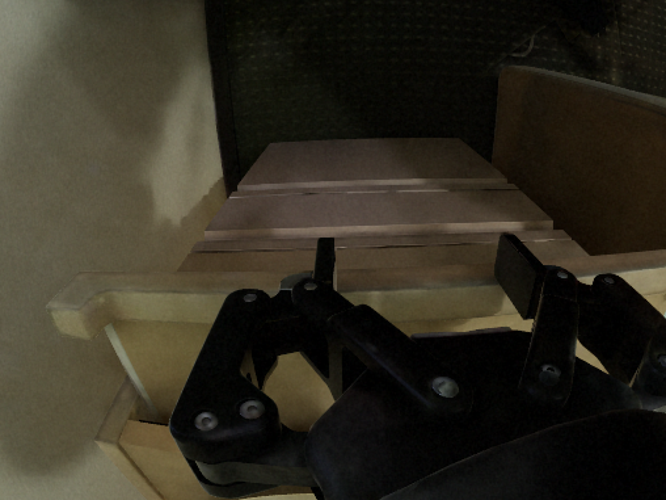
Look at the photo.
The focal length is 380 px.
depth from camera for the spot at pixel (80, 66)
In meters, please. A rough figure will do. Close to 0.28 m.
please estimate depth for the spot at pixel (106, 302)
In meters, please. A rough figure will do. Its depth is about 0.17 m.
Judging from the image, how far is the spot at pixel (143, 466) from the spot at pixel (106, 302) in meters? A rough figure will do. Around 0.12 m, point to point.
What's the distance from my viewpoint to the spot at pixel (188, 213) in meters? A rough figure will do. Roughly 0.57 m.
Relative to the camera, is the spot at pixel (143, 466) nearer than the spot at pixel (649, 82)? yes
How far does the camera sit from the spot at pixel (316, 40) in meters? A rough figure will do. That's 0.70 m.
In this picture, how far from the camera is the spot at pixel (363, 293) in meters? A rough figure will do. Maybe 0.16 m.
